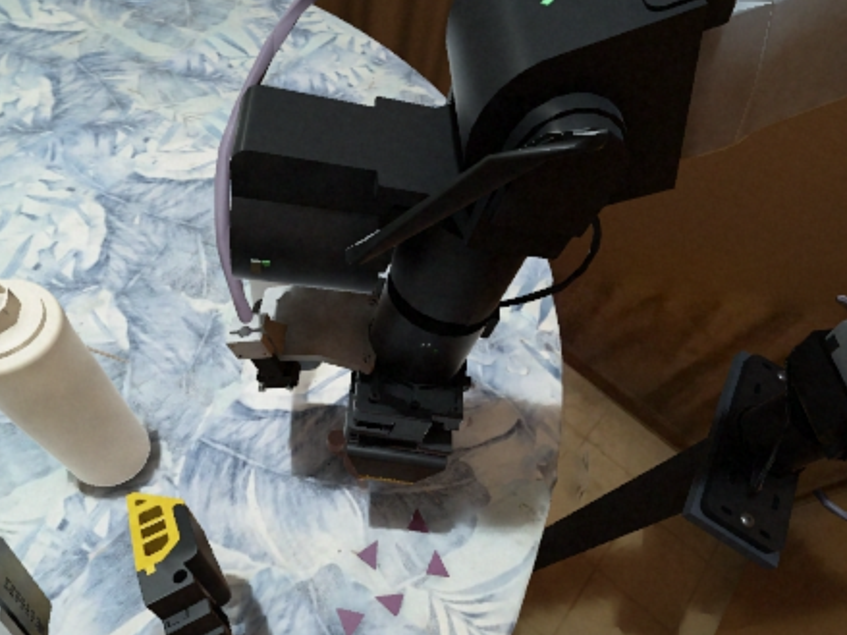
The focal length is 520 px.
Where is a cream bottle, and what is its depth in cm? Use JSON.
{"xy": [4, 340], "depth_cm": 24.2}
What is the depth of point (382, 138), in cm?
18.6
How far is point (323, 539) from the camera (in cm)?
40.2
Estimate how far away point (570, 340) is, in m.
1.404
